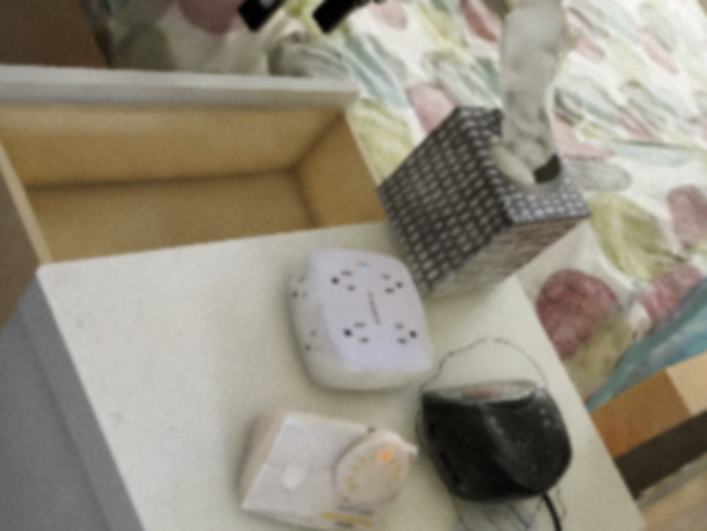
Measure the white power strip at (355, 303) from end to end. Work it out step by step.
Actual size ≈ 11.3 cm
Edge pixels: (342, 250), (376, 389)
Size in the image = √((376 − 342)² + (389 − 250)²) = 143 px
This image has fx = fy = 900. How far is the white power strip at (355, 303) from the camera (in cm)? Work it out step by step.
Depth = focal length × actual size ÷ size in the image = 900 × 11.3 ÷ 143 = 71.1 cm
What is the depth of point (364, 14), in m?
1.408
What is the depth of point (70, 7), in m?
1.600
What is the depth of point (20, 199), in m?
0.676
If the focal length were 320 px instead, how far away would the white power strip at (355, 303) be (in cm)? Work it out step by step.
Depth = focal length × actual size ÷ size in the image = 320 × 11.3 ÷ 143 = 25.3 cm
